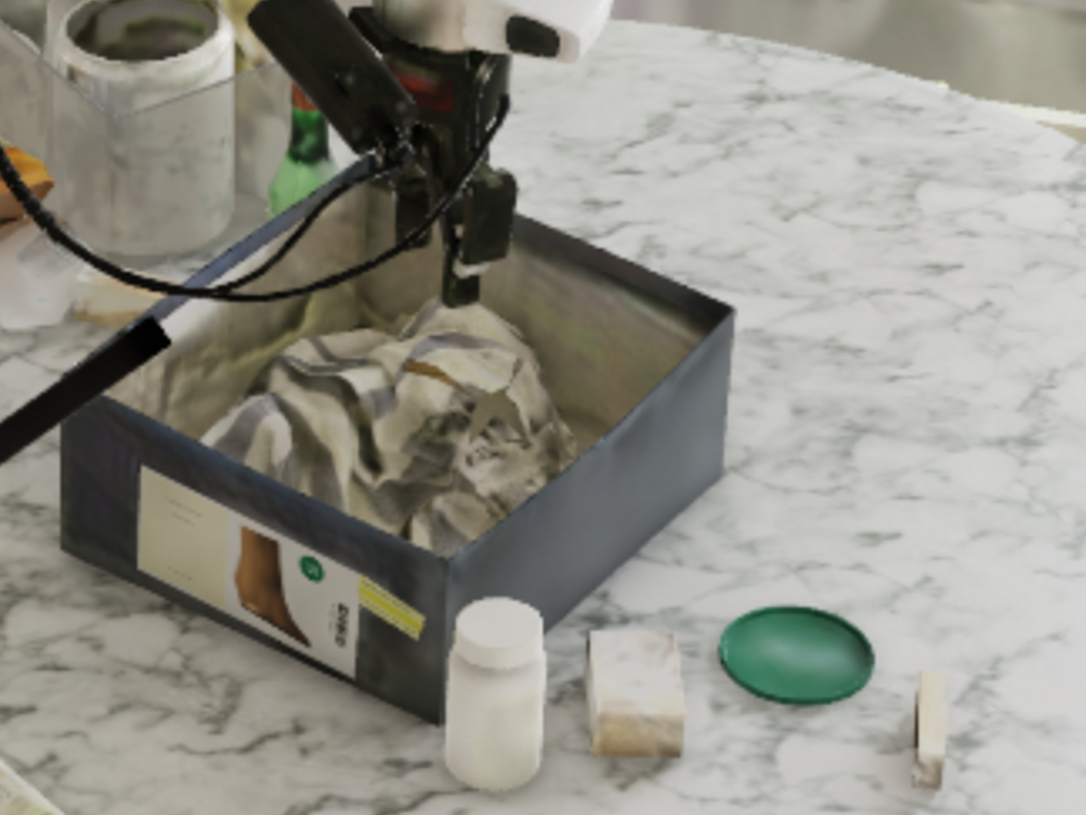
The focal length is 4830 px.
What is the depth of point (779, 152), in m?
3.196
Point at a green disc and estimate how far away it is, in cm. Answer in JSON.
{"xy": [809, 662], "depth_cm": 273.3}
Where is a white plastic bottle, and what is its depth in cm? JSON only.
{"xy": [497, 712], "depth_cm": 260.3}
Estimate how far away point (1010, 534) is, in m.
2.844
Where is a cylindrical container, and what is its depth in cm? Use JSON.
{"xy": [192, 38], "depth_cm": 309.0}
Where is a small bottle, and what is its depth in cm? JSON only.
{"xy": [5, 799], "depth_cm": 257.8}
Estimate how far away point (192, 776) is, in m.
2.639
